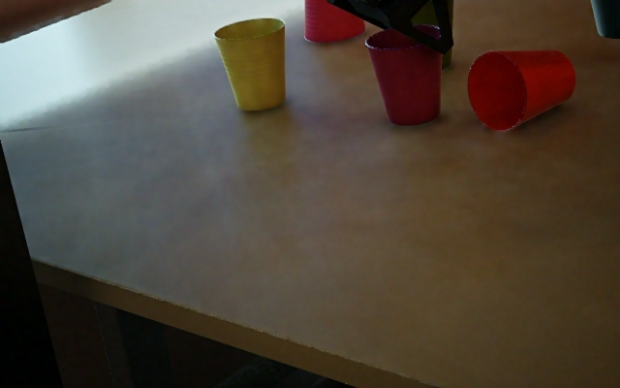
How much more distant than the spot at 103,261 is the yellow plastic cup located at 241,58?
0.27 m
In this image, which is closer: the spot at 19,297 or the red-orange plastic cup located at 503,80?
The spot at 19,297
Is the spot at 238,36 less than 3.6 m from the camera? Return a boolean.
True
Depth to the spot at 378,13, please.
1.25 m
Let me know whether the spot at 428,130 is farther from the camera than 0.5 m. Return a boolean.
True
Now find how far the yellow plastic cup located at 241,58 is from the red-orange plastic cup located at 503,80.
0.27 m
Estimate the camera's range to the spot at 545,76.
1.27 m
